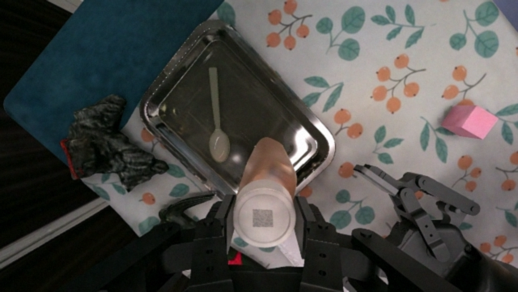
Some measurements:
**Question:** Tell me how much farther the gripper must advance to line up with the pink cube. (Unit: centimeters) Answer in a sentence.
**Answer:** Along the gripper's pointing direction, the pink cube lies ahead of the fingertips by 16.1 cm.

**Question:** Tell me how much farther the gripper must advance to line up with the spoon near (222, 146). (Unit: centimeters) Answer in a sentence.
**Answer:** Along the gripper's pointing direction, the spoon lies ahead of the fingertips by 19.2 cm.

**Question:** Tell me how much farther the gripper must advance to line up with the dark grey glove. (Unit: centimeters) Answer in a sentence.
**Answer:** Along the gripper's pointing direction, the dark grey glove lies ahead of the fingertips by 17.3 cm.

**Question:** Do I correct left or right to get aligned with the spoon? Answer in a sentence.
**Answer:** Measured against the claw, the spoon lies left.

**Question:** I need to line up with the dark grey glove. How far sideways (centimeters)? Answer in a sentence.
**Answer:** The sideways correction needed to align the end effector with the dark grey glove is 23.9 cm to the left.

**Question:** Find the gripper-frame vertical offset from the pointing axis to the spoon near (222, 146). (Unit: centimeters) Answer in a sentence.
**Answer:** For the arm to point straight at the spoon near (222, 146), its up/down shift in the gripper's own frame is 1.2 cm up.

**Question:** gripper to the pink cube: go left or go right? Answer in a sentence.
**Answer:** The pink cube is positioned to the gripper's right.

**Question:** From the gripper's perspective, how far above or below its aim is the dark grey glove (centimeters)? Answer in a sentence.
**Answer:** In the eye-in-hand camera, the up/down gap between the gripper's aim and the dark grey glove is 2.0 cm up.

